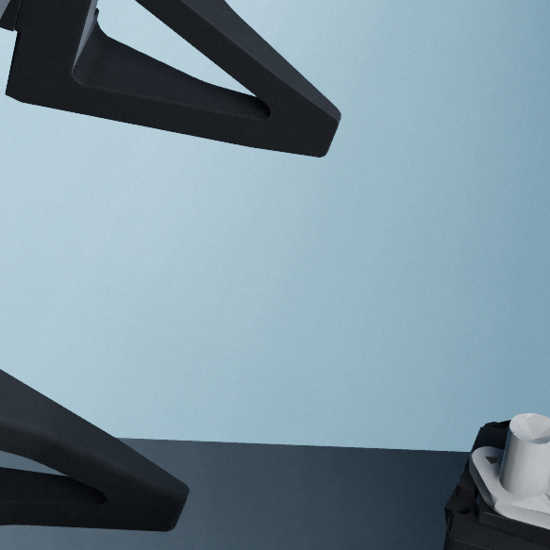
Q: Work out how far the spot at pixel [382, 503] is from the camera's viewpoint. (Unit: cm)
A: Along the camera's viewing axis, the spot at pixel [382, 503] is 165 cm out.
Q: quick q: the spot at pixel [75, 102] under 50 cm from the cam?
A: Nope
Q: The spot at pixel [54, 544] is further than the spot at pixel [496, 525] by how much (cm)?
A: The difference in camera distance, the spot at pixel [54, 544] minus the spot at pixel [496, 525], is 118 cm.
